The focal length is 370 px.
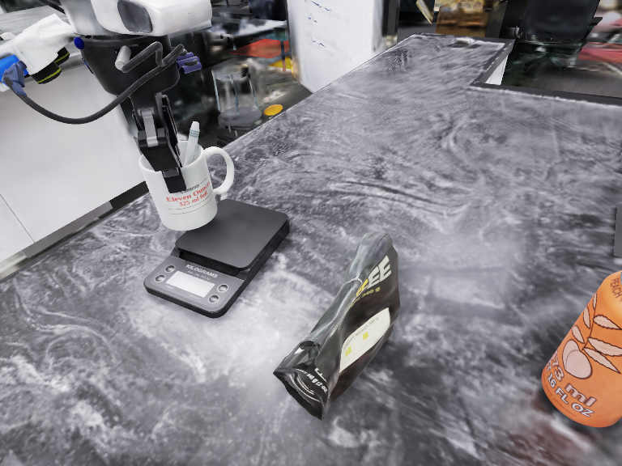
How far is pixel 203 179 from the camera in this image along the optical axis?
481mm

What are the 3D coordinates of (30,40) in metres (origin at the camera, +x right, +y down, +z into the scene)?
(-0.219, -0.151, 0.286)

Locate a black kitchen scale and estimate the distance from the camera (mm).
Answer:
(201, 260), 520 mm

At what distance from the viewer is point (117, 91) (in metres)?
0.349

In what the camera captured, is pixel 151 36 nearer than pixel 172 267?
Yes

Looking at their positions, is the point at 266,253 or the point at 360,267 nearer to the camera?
the point at 360,267

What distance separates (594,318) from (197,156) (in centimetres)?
47.0

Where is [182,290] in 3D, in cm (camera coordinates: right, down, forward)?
(-16.5, 7.5, 47.2)

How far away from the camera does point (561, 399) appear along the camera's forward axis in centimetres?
33.4

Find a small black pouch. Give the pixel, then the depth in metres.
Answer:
(334, 353), 0.312 metres

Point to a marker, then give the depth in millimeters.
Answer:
[193, 130], 479 millimeters

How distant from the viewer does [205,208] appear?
0.501 meters

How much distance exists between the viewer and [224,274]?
0.490 meters

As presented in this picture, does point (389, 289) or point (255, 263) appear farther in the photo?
point (255, 263)

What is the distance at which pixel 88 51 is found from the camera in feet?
1.086

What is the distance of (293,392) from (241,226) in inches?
10.20

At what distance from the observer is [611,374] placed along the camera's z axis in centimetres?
28.4

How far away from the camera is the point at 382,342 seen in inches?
15.98

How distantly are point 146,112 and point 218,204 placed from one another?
0.242 metres

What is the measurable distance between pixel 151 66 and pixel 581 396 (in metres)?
0.482
